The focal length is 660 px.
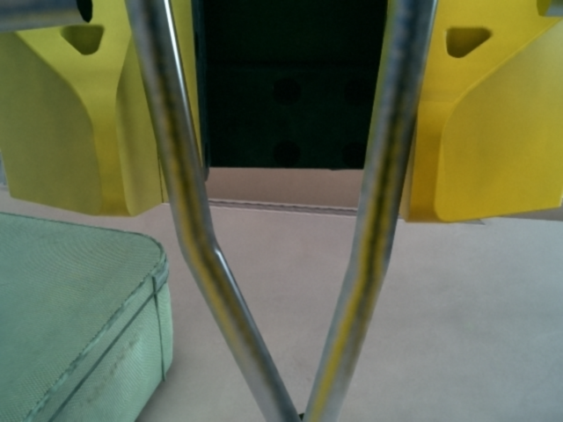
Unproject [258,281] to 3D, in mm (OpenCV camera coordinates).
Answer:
(-21, 63, 586)

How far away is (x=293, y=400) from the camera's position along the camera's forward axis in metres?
0.454

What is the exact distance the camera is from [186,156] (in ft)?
0.245

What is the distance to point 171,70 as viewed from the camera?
70 mm

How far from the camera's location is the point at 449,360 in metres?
0.494

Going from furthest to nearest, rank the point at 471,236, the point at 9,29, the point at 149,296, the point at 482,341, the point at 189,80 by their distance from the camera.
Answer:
1. the point at 471,236
2. the point at 482,341
3. the point at 149,296
4. the point at 189,80
5. the point at 9,29

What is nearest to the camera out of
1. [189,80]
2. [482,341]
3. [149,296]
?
[189,80]

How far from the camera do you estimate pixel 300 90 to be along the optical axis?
0.498ft

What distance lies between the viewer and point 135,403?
1.387 ft

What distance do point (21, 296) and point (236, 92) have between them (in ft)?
0.958

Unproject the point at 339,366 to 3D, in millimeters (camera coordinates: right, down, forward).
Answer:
(7, 20, 84)

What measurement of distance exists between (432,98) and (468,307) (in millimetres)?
513

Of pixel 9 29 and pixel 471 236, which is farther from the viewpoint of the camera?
pixel 471 236

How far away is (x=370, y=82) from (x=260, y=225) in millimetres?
537

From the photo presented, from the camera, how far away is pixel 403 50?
6.5 centimetres

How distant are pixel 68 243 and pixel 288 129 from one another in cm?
33.4

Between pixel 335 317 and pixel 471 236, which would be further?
pixel 471 236

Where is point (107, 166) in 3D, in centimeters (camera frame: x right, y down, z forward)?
(-1.9, -0.5, 7.3)

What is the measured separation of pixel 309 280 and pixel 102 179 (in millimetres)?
520

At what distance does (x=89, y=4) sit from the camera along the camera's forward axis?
6.8 centimetres

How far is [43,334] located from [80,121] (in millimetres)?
317

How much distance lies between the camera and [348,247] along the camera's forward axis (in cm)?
64.1

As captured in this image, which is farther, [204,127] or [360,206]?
[204,127]
